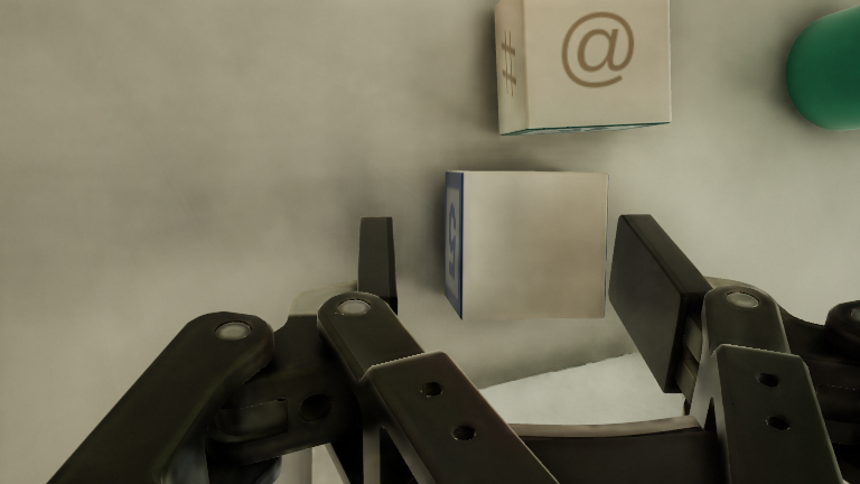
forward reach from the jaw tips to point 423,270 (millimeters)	9
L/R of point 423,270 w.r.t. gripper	left
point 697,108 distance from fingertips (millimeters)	61
